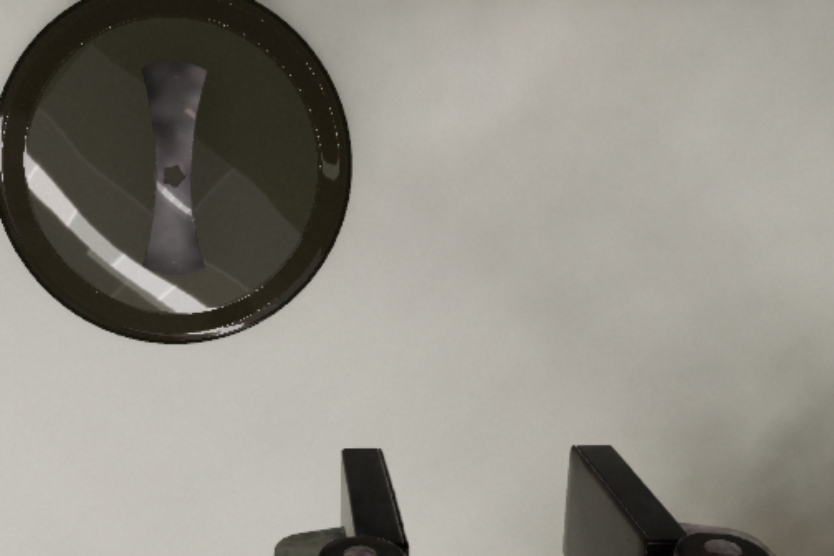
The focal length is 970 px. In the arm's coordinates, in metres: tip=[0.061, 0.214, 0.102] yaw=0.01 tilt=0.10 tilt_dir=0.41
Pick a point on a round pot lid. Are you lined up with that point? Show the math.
Round pot lid: at (121, 174)
Where the gripper would land: (337, 315)
Offset right in the image ≈ -0.068 m
Offset up in the image ≈ 0.048 m
Image right, in the arm's axes = (cos(yaw), sin(yaw)) = (cos(0.01), sin(0.01)) = (1.000, 0.010)
Image up, in the arm's axes = (-sin(yaw), cos(yaw)) = (-0.010, 1.000)
Move = offset right × image right + offset up × image up = -0.068 × (1.000, 0.010) + 0.048 × (-0.010, 1.000) = (-0.068, 0.047) m
Target = tip + move = (0.061, 0.214) + (-0.068, 0.047) = (-0.007, 0.261) m
Length of the move = √((-0.068)² + 0.047²) = 0.083 m
Lined up (within 0.02 m)? 0.083 ≥ 0.02, so no
